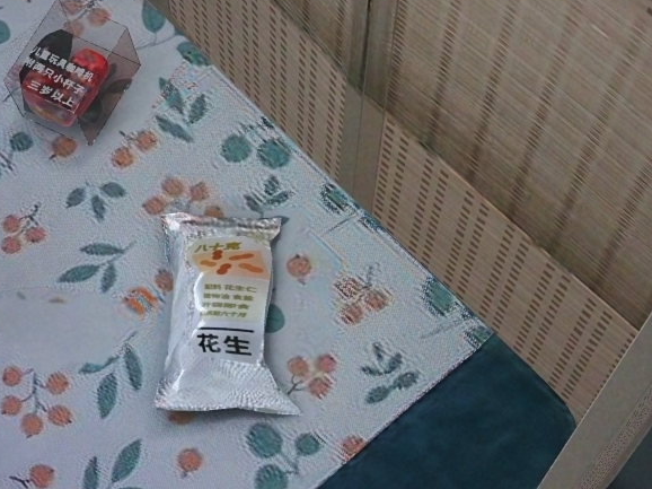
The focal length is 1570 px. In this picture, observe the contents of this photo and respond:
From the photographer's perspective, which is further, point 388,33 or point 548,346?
point 548,346

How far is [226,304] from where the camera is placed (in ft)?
4.963

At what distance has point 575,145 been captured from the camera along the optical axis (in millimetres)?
1653

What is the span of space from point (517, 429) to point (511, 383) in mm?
47

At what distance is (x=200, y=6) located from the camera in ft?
7.546

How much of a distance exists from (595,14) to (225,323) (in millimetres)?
456

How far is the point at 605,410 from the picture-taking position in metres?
0.661

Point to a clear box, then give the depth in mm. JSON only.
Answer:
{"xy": [51, 67], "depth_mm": 1567}

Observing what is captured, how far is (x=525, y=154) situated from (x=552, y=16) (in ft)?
0.875

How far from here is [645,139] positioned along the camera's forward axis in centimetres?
154.5

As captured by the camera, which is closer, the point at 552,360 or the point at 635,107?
the point at 635,107

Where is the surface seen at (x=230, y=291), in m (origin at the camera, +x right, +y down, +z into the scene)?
(-0.092, 0.046, 1.519)

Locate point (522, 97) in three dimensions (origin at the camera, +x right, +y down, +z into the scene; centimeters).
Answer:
(21.0, -15.6, 166.4)

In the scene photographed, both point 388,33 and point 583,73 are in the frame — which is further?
point 388,33

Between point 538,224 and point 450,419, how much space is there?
405 mm

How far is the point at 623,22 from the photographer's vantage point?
1.431m

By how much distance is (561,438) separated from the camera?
59.48 inches

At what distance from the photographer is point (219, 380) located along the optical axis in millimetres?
1495
